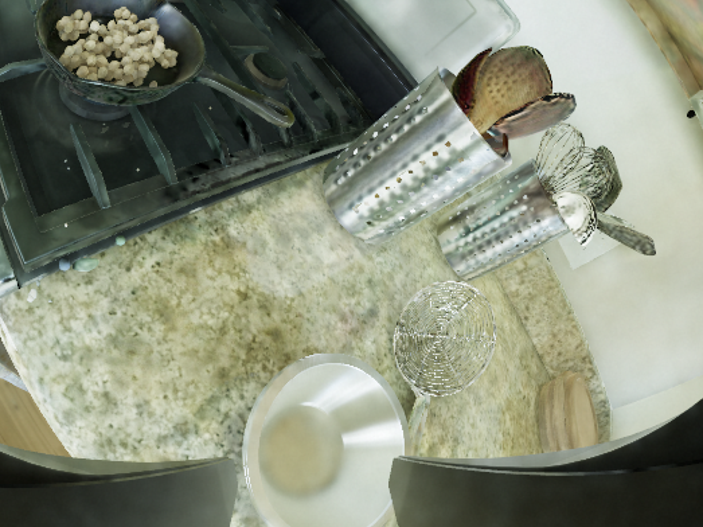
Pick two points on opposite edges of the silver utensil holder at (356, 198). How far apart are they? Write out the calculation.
Physical span ≈ 11.0 cm
Edges: (377, 121), (440, 209)
Apparent span = √((440 − 377)² + (209 − 121)²) = 108 px
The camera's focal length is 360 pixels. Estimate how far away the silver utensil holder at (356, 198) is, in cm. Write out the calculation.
Depth = focal length × physical span ÷ apparent span = 360 × 11.0 ÷ 108 = 36.7 cm
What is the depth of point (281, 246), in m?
0.329
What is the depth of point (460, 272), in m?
0.500
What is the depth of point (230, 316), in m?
0.264
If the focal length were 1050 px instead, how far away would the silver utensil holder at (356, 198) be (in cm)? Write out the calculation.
Depth = focal length × physical span ÷ apparent span = 1050 × 11.0 ÷ 108 = 106.9 cm
